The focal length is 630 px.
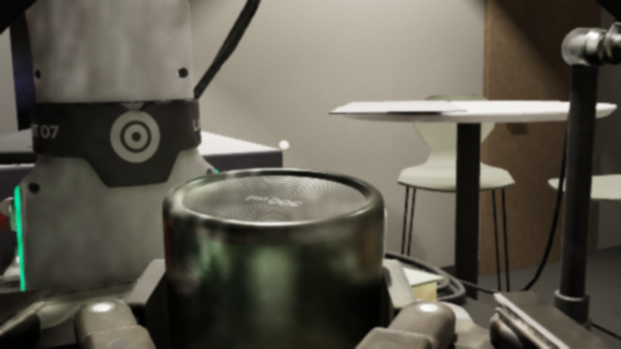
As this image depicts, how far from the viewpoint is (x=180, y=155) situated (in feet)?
1.444

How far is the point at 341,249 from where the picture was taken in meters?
0.149

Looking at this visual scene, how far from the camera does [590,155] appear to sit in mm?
496

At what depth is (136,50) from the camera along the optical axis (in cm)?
40.8

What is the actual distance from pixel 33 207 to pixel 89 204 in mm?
42

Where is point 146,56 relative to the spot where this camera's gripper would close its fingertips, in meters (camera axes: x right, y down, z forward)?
(-0.098, -0.112, 0.222)

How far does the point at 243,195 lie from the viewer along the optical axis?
0.176 metres

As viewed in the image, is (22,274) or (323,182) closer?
(323,182)

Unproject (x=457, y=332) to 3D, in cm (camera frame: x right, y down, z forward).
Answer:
(3.3, 3.5, 14.0)

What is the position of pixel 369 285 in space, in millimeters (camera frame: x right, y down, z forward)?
(15, 28, 160)

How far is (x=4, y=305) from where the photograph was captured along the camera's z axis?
0.133 m

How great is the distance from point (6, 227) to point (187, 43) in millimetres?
249

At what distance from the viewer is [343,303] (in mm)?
154

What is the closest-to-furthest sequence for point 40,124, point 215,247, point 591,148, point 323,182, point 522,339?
point 522,339 < point 215,247 < point 323,182 < point 40,124 < point 591,148

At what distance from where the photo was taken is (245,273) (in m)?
0.146

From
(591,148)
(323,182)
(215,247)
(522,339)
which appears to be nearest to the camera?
(522,339)

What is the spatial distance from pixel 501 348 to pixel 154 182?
32.7 cm

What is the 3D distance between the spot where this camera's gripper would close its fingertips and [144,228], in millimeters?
252

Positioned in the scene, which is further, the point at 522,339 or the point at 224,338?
the point at 224,338

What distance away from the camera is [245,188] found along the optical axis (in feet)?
0.601

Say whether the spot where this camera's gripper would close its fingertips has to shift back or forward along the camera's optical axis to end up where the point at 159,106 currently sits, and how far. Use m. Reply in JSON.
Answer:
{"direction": "forward", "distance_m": 0.228}

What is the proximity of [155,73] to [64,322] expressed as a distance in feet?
0.967

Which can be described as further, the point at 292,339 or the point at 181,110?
the point at 181,110

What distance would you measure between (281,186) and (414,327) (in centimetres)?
7.0

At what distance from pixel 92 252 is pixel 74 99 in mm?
101

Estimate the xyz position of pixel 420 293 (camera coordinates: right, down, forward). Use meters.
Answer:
(0.062, 0.068, 0.355)

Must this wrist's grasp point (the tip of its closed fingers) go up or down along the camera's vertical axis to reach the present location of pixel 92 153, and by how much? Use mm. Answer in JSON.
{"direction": "up", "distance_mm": 47}
